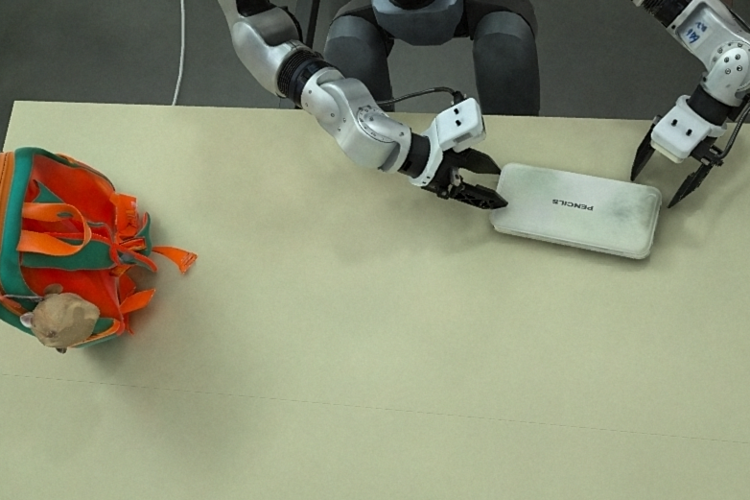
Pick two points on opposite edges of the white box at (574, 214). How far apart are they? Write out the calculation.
Physical size ≈ 9.0 cm
Opposite edges: (568, 245), (582, 174)
Apparent size = √((582 - 568)² + (245 - 174)²) = 72 px
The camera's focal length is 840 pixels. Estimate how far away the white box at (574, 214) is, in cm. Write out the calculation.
Distance from the camera = focal length × physical size / apparent size = 840 × 9.0 / 72 = 105.0 cm
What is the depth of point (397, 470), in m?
1.020
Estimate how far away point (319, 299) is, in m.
1.085
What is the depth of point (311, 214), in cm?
111.4
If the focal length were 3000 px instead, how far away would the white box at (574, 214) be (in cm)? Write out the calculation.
Distance from the camera = focal length × physical size / apparent size = 3000 × 9.0 / 72 = 375.0 cm
